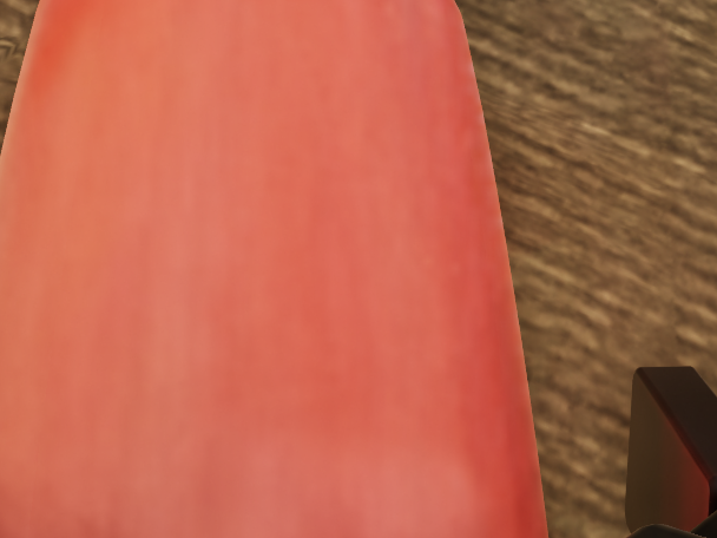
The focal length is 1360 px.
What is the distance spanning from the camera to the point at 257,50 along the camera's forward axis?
0.15m

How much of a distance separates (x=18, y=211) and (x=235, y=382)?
3.6cm

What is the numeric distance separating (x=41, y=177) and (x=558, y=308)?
0.09m

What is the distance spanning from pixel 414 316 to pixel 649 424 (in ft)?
0.12

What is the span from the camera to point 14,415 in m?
0.14

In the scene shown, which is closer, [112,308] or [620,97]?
[112,308]

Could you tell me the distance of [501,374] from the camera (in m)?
0.15

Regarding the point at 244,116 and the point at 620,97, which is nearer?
the point at 244,116

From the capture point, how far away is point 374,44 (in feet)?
0.50

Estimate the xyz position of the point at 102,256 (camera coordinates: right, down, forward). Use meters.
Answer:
(-0.027, -0.001, 0.141)

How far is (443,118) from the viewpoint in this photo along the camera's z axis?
0.16m

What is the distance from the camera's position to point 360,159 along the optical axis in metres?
0.15

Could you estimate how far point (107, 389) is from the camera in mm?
136

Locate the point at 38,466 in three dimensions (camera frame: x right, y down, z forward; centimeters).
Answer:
(-3.2, 2.0, 13.6)

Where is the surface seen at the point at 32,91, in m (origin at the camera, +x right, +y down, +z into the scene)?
(-0.038, -0.021, 0.158)

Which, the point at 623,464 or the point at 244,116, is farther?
the point at 623,464

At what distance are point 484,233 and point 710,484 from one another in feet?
0.13

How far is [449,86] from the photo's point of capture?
159mm

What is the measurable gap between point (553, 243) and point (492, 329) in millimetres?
58

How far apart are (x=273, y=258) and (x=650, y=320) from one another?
0.09 meters

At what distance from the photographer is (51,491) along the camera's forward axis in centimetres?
13.5
